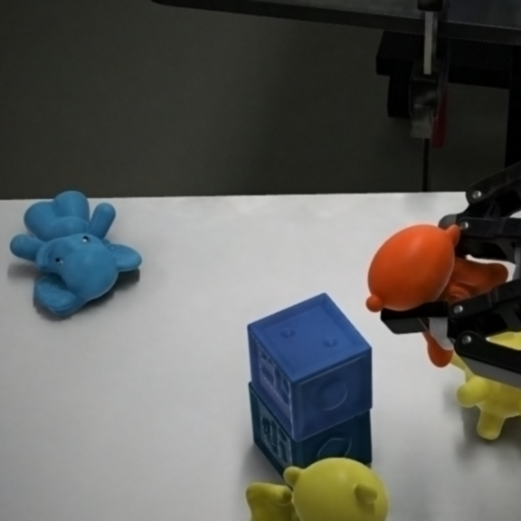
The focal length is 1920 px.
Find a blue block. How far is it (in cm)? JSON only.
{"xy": [300, 366], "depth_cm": 108.9}
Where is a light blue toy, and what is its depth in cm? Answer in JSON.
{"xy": [74, 275], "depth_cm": 125.5}
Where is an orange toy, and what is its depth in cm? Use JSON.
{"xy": [411, 283], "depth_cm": 98.4}
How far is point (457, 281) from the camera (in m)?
1.026
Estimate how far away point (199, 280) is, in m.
1.289
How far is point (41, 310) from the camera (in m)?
1.270
